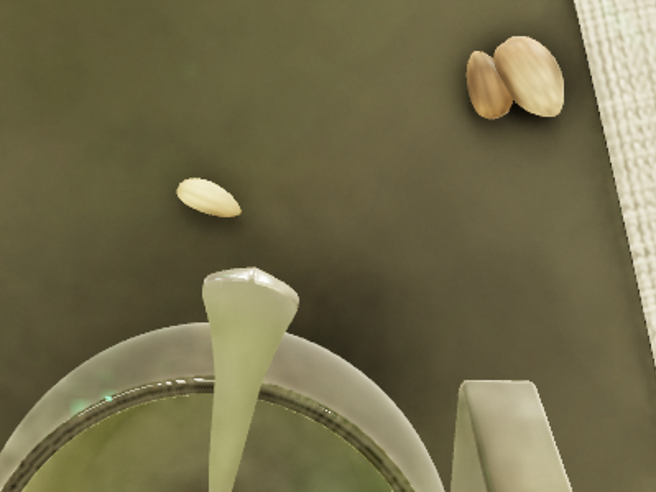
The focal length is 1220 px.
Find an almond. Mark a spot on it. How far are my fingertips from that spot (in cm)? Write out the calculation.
Where the fingertips would meet: pixel (206, 447), depth ≈ 12.4 cm
Almond: pixel (543, 81), depth ≈ 31.6 cm
Ahead = object depth − fingertip depth = 31.6 − 12.4 = 19.2 cm
Right of the fingertips ≈ 7.4 cm
Down from the fingertips ≈ -7.8 cm
Straight-line distance = √(ahead² + right² + down²) = √(19.2² + 7.4² + (-7.8)²) = 22.0 cm
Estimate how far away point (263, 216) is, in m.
0.326
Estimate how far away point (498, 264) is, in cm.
32.8
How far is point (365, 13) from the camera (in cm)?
32.4
